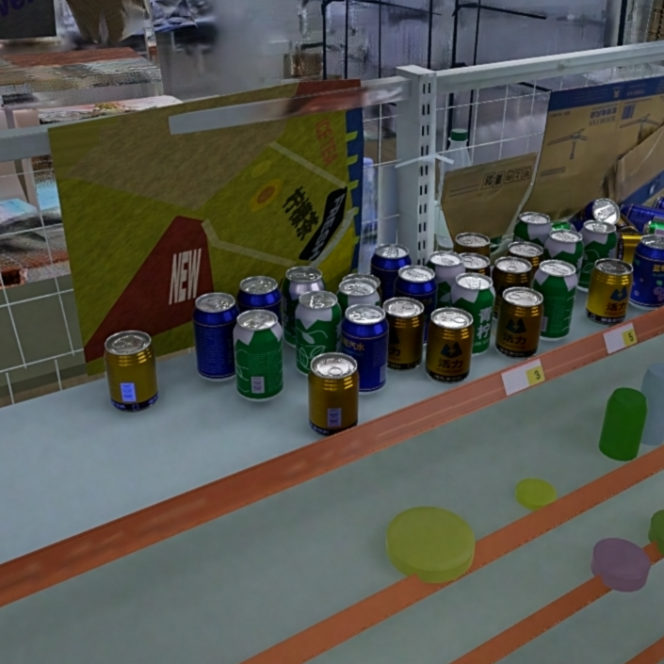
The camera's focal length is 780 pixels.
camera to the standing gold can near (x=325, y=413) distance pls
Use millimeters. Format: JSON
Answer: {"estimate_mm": 991}
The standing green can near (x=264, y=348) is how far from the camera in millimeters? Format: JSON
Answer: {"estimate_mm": 1030}
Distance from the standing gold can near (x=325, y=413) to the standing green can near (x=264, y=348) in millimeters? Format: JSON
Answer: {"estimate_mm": 121}
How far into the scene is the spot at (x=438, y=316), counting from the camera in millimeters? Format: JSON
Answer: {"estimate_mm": 1109}
